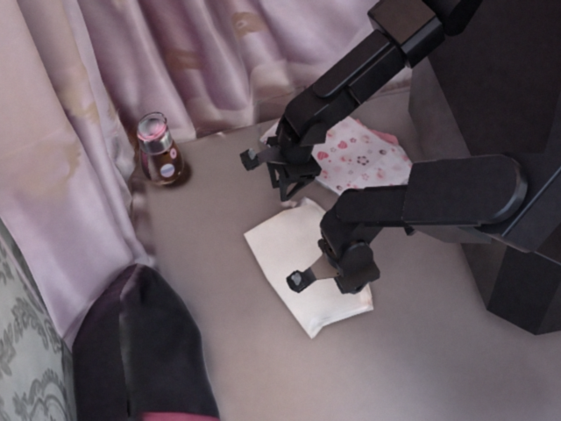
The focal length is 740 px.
* **point-to-point distance pixel (347, 243)–the brown bottle at pixel (173, 161):** 0.51 meters
* **the brown bottle at pixel (173, 161) distance from lens:** 1.46 meters
* **farthest of pixel (347, 243) and pixel (282, 162):** pixel (282, 162)
